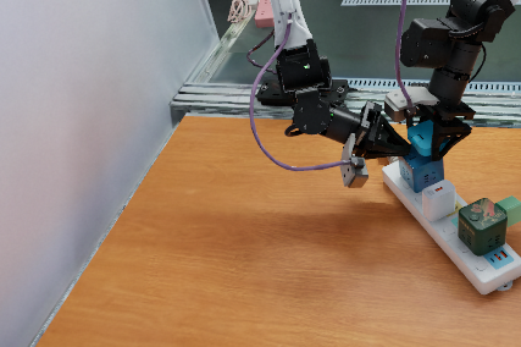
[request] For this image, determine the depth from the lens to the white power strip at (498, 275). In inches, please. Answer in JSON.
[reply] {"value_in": 35.4}
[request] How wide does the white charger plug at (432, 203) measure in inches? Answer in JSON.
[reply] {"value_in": 2.1}
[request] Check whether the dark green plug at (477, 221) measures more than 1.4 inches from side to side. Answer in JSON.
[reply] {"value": true}
